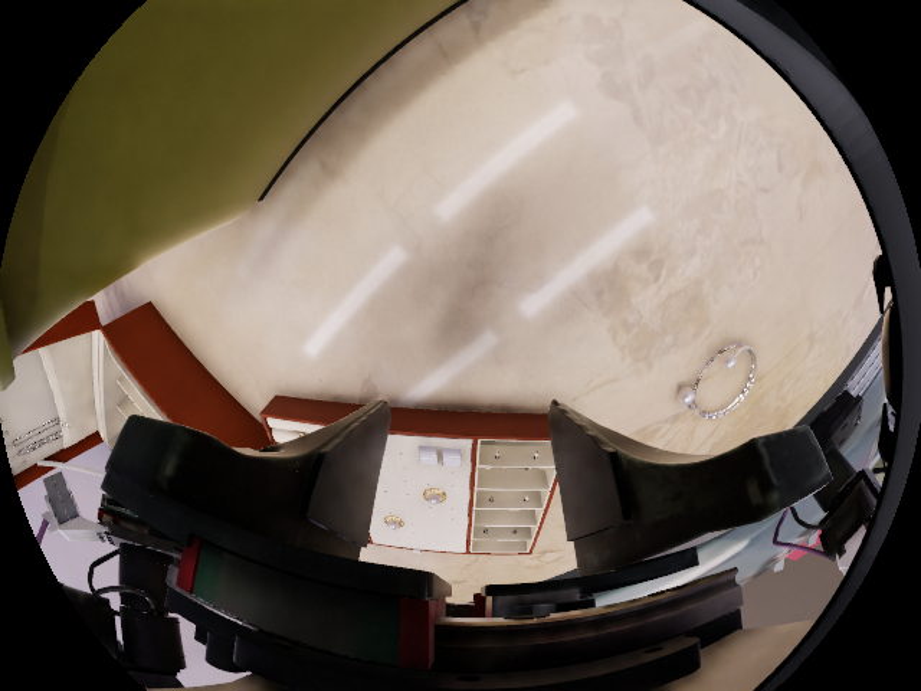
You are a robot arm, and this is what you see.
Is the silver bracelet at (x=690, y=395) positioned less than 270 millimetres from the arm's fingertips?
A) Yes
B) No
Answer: A
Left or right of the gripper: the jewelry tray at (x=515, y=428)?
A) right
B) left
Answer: A
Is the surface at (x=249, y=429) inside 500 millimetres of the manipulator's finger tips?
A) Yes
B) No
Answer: A
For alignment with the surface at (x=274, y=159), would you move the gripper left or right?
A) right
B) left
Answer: B
